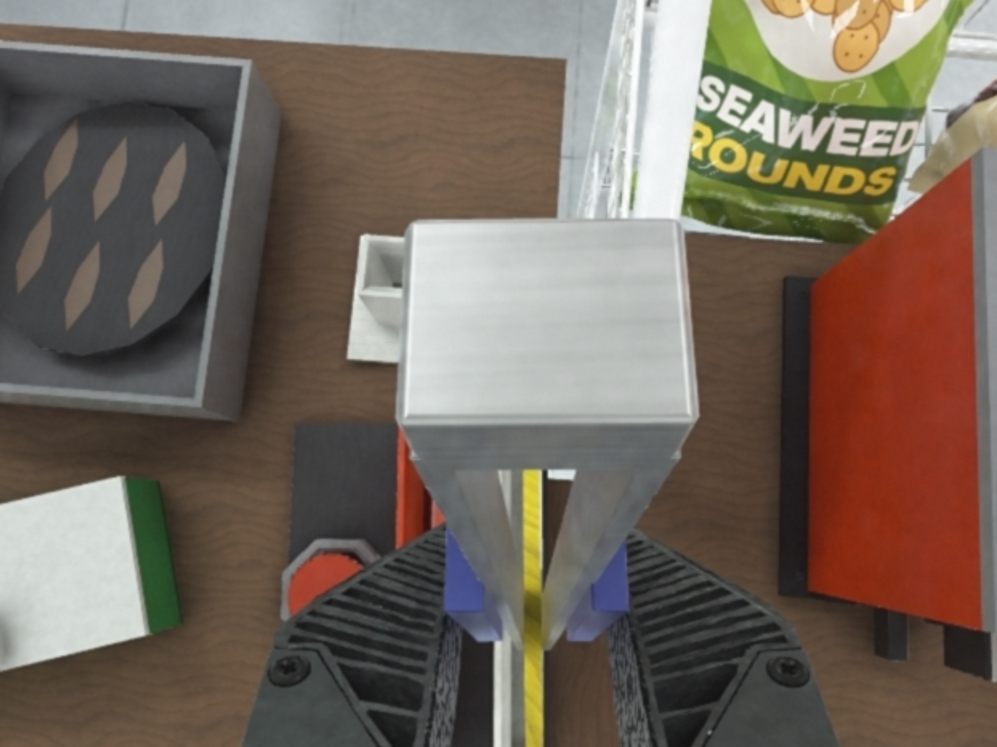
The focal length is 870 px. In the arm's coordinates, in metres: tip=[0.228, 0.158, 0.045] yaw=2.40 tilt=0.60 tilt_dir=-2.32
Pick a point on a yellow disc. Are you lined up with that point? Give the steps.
Yellow disc: pixel (534, 489)
Where the gripper would land if it went straight down: (528, 530)
Offset right in the picture ≈ 0.001 m
Offset up in the picture ≈ 0.012 m
Picture right, in the arm's axes = (cos(yaw), sin(yaw)) = (cos(2.40), sin(2.40)) = (-0.737, 0.675)
Picture up, in the arm's axes = (-sin(yaw), cos(yaw)) = (-0.675, -0.737)
Move = offset right * picture right + offset up * picture up = 0.001 * (-0.737, 0.675) + 0.012 * (-0.675, -0.737) = (-0.009, -0.008) m
Goal = tip + move = (0.228, 0.158) + (-0.009, -0.008) = (0.219, 0.150) m
Distance to move = sqrt((-0.009)^2 + (-0.008)^2) = 0.012 m
Lined up (within 0.02 m)? 0.012 < 0.02, so yes
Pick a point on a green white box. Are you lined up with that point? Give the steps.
Green white box: pixel (36, 566)
Where the gripper would land if it went straight down: (528, 530)
Offset right in the picture ≈ -0.231 m
Offset up in the picture ≈ -0.019 m
Picture right, in the arm's axes = (cos(yaw), sin(yaw)) = (cos(2.40), sin(2.40)) = (-0.737, 0.675)
Picture up, in the arm's axes = (-sin(yaw), cos(yaw)) = (-0.675, -0.737)
Move = offset right * picture right + offset up * picture up = -0.231 * (-0.737, 0.675) + (-0.019) * (-0.675, -0.737) = (0.183, -0.142) m
Goal = tip + move = (0.228, 0.158) + (0.183, -0.142) = (0.411, 0.016) m
Distance to move = sqrt(0.183^2 + (-0.142)^2) = 0.232 m
Lined up (within 0.02 m)? 0.232 >= 0.02, so no
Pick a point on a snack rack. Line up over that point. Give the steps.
Snack rack: pixel (683, 18)
Where the gripper would land if it went straight down: (528, 530)
Offset right in the picture ≈ 0.050 m
Offset up in the picture ≈ 0.164 m
Picture right, in the arm's axes = (cos(yaw), sin(yaw)) = (cos(2.40), sin(2.40)) = (-0.737, 0.675)
Picture up, in the arm's axes = (-sin(yaw), cos(yaw)) = (-0.675, -0.737)
Move = offset right * picture right + offset up * picture up = 0.050 * (-0.737, 0.675) + 0.164 * (-0.675, -0.737) = (-0.148, -0.087) m
Goal = tip + move = (0.228, 0.158) + (-0.148, -0.087) = (0.080, 0.071) m
Distance to move = sqrt((-0.148)^2 + (-0.087)^2) = 0.172 m
Lined up before the move (within 0.02 m)? 0.172 >= 0.02, so no
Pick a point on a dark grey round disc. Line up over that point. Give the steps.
Dark grey round disc: pixel (103, 231)
Where the gripper would land if it went straight down: (528, 530)
Offset right in the picture ≈ -0.227 m
Offset up in the picture ≈ 0.156 m
Picture right, in the arm's axes = (cos(yaw), sin(yaw)) = (cos(2.40), sin(2.40)) = (-0.737, 0.675)
Picture up, in the arm's axes = (-sin(yaw), cos(yaw)) = (-0.675, -0.737)
Move = offset right * picture right + offset up * picture up = -0.227 * (-0.737, 0.675) + 0.156 * (-0.675, -0.737) = (0.062, -0.268) m
Goal = tip + move = (0.228, 0.158) + (0.062, -0.268) = (0.290, -0.110) m
Distance to move = sqrt(0.062^2 + (-0.268)^2) = 0.275 m
Lined up before the move (within 0.02 m)? 0.275 >= 0.02, so no
